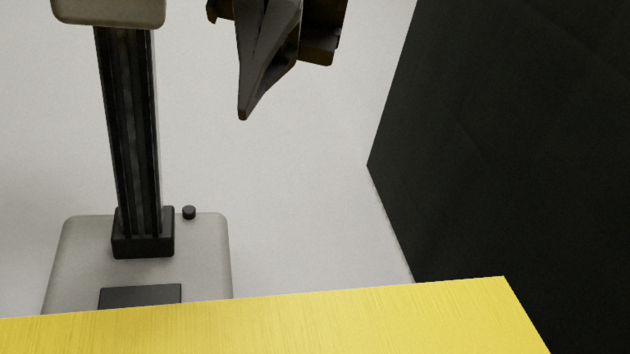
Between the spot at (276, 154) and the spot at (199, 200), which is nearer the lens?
the spot at (199, 200)
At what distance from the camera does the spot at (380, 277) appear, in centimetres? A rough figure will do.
165 cm
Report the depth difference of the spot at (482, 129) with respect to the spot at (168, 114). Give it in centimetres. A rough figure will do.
-90 cm
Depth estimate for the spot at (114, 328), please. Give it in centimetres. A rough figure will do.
56 cm
